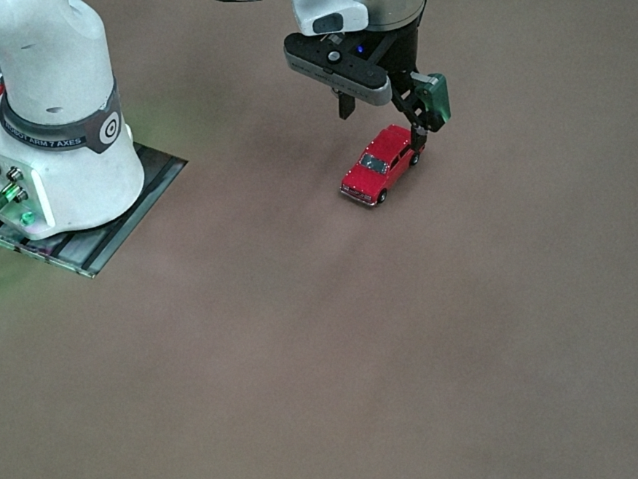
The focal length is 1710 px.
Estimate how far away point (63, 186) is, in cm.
179.2
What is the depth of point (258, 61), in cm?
201.8
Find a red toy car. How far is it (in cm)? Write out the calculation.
Pixel: (382, 165)
Opposite edges: (363, 151), (396, 180)
Size in pixels = √((396 − 363)² + (180 − 151)²) = 44 px
Real size ≈ 4.9 cm
Depth = focal length × real size / size in pixels = 1710 × 4.9 / 44 = 190.4 cm
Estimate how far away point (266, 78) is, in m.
1.998
